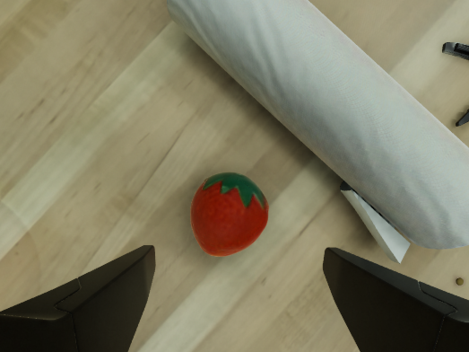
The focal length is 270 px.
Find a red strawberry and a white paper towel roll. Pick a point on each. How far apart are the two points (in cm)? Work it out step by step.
Red strawberry: at (227, 226), depth ≈ 13.5 cm
White paper towel roll: at (464, 203), depth ≈ 12.4 cm
Gap in the image plane ≈ 11.1 cm
Depth gap = 13.5 − 12.4 = 1.1 cm
Straight-line distance = √(gap in the image plane² + depth gap²) = √(11.1² + 1.1²) = 11.2 cm
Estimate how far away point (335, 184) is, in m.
0.177
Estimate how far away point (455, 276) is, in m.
0.177
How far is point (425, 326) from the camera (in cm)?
6.0
